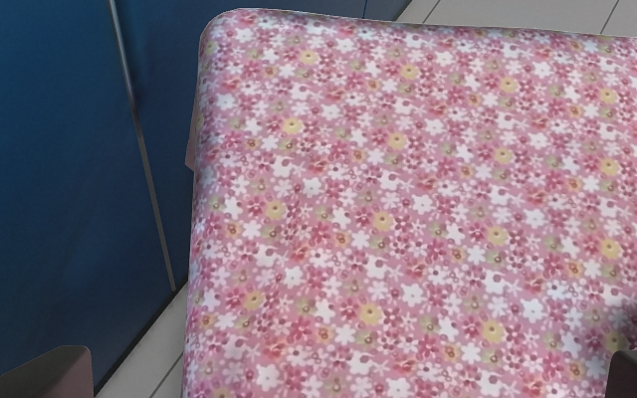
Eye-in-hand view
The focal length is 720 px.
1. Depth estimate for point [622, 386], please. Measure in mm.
About 103 mm from the camera.
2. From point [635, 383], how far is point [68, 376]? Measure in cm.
Just about 7.7 cm.
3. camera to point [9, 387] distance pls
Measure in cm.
Looks like 8.5 cm.
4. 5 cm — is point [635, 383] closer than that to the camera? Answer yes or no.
no
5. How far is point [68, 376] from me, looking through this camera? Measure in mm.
92 mm or so.
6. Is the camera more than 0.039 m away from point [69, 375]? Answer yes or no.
yes
